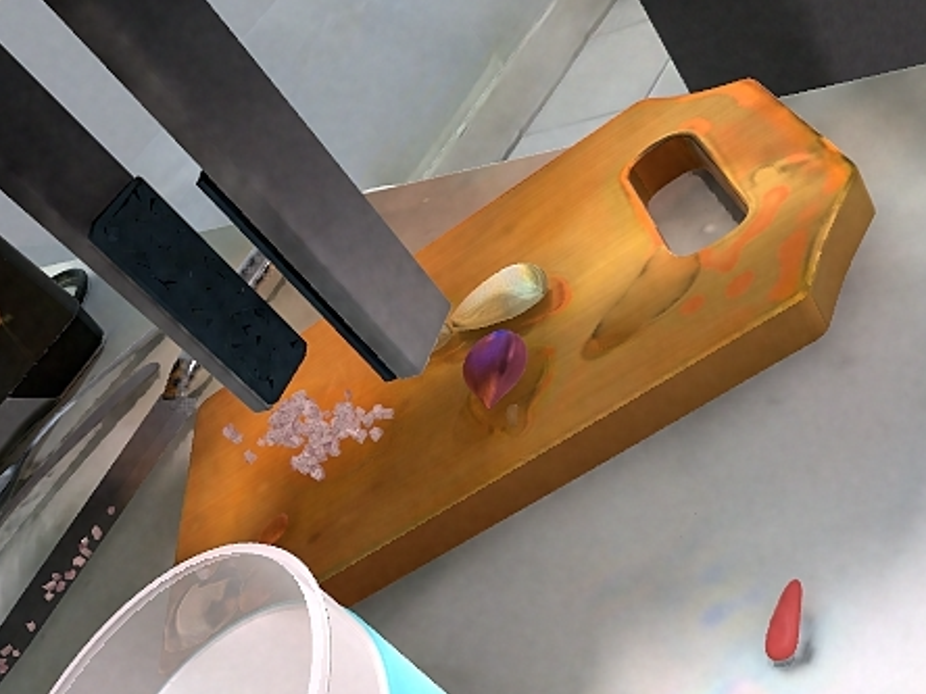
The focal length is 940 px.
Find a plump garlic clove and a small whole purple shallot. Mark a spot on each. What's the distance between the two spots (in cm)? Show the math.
Plump garlic clove: pixel (507, 301), depth ≈ 27.0 cm
Small whole purple shallot: pixel (495, 369), depth ≈ 24.7 cm
Gap in the image plane ≈ 2.2 cm
Depth gap = 27.0 - 24.7 = 2.3 cm
Straight-line distance = √(gap in the image plane² + depth gap²) = √(2.2² + 2.3²) = 3.2 cm
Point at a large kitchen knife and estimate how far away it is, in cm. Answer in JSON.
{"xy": [42, 595], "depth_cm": 37.5}
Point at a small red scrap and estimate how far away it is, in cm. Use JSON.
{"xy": [787, 601], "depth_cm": 17.9}
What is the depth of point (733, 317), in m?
0.221
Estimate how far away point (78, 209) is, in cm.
17.9
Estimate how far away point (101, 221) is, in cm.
18.1
